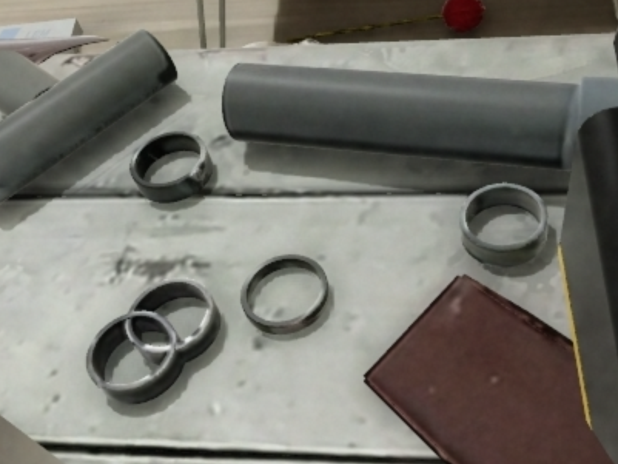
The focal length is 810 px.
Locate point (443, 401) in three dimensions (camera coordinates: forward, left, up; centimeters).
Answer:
(22.8, -3.9, -4.9)

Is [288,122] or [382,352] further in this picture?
[288,122]

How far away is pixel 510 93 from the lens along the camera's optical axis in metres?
0.263

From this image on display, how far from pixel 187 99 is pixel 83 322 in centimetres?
11.0

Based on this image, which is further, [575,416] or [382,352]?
[382,352]

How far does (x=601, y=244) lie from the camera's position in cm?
11.9

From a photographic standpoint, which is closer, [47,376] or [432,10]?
[47,376]

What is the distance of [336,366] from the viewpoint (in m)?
0.249

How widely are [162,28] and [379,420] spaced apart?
2.547 feet

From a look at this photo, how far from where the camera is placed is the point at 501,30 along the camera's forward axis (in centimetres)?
81.7

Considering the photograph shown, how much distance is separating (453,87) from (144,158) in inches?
4.86

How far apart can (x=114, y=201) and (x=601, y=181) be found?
22.8 cm

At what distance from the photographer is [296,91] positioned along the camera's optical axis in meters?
0.290

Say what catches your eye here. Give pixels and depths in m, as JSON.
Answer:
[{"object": "gray pipe", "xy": [504, 110], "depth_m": 0.262}]

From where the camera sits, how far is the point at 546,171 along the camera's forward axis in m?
0.280

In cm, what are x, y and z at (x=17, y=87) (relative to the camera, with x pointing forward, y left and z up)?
(33.2, 11.3, 5.7)

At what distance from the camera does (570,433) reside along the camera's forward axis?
0.212 m

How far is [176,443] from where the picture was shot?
0.801 ft
